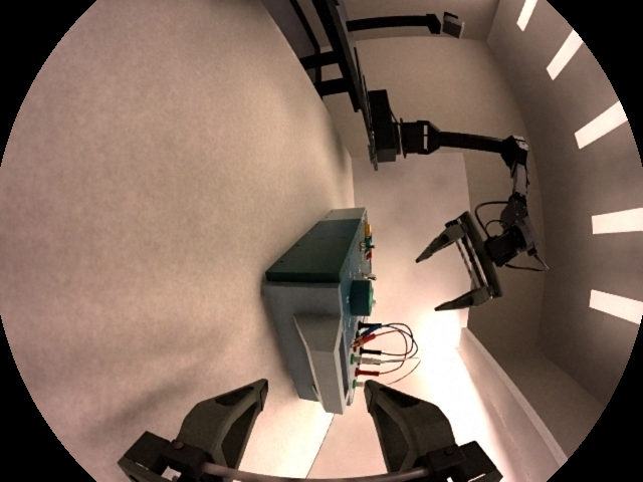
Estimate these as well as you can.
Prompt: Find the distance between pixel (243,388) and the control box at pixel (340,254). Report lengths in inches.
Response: 6.3

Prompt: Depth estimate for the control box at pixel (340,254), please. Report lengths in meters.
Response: 0.240

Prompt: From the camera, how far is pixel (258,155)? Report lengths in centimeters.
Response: 22.2

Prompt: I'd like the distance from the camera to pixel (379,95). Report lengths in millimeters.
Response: 552

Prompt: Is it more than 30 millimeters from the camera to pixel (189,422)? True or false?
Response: true

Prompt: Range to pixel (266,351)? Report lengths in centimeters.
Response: 22.0

